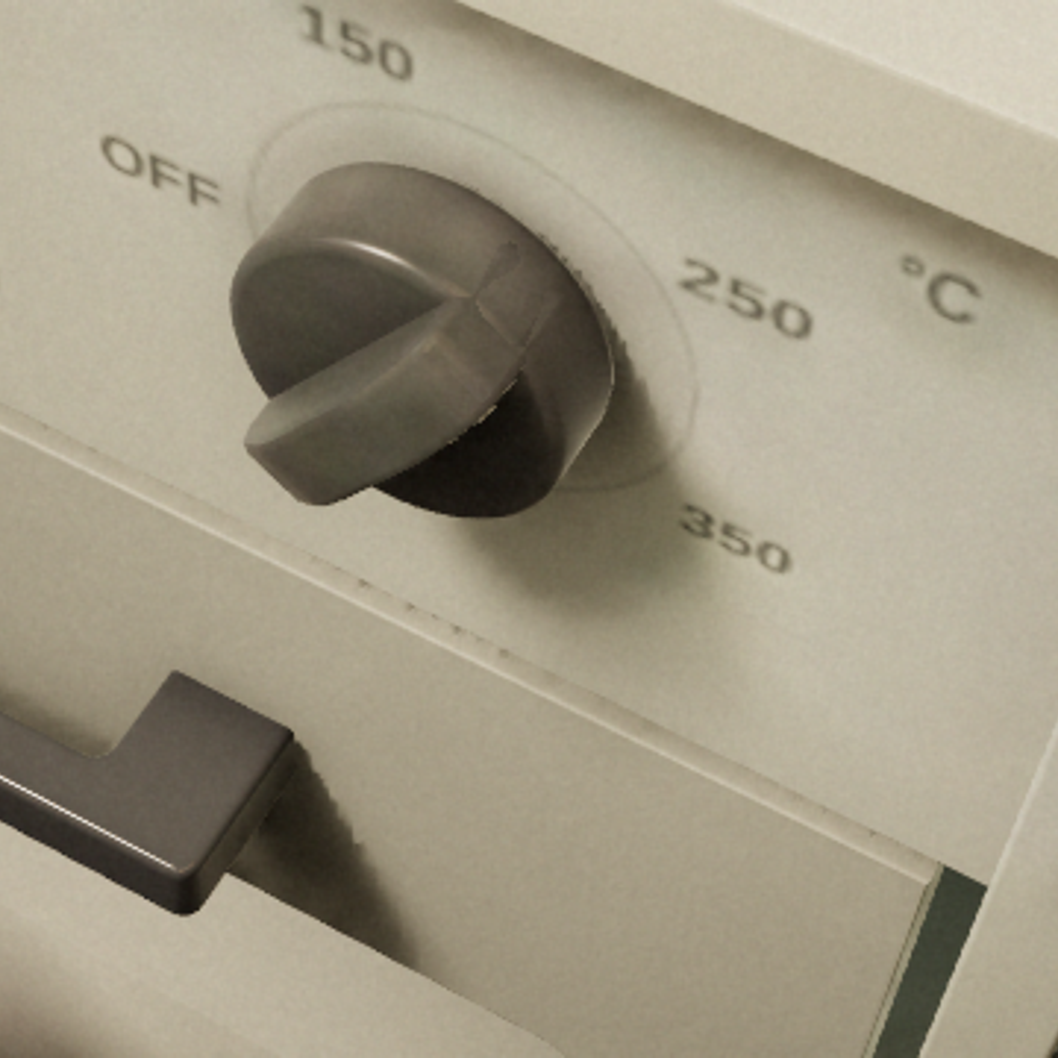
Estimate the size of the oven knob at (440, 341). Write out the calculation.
Actual span ≈ 4.0 cm
Opposite edges: (232, 323), (610, 356)
Span in the image = sqrt((610 - 232)^2 + (356 - 323)^2) = 379 px
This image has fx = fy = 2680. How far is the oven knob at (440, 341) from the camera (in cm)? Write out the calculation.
Depth = focal length * actual span / span in the image = 2680 * 4.0 / 379 = 28.3 cm
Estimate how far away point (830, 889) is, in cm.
32.3
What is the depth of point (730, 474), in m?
0.275
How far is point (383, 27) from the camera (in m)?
0.250
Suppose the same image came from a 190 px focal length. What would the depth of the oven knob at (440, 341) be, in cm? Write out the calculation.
Depth = focal length * actual span / span in the image = 190 * 4.0 / 379 = 2.0 cm
